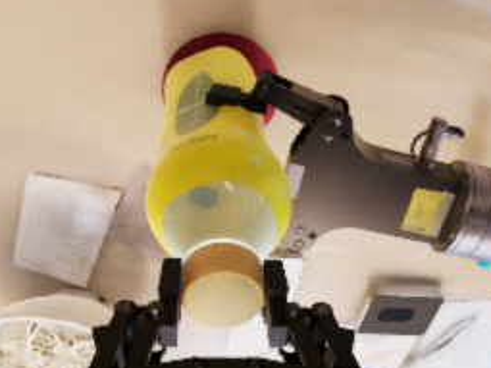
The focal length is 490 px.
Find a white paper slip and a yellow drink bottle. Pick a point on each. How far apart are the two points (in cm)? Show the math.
White paper slip: pixel (45, 239), depth ≈ 44.1 cm
Yellow drink bottle: pixel (237, 180), depth ≈ 20.0 cm
Gap across the image ≈ 18.6 cm
Depth gap = 44.1 − 20.0 = 24.1 cm
Straight-line distance = √(gap across the image² + depth gap²) = √(18.6² + 24.1²) = 30.4 cm
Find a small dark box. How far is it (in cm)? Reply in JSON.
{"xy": [382, 305], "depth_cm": 45.5}
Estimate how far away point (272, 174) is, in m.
0.211
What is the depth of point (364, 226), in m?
0.267
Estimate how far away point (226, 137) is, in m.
0.216
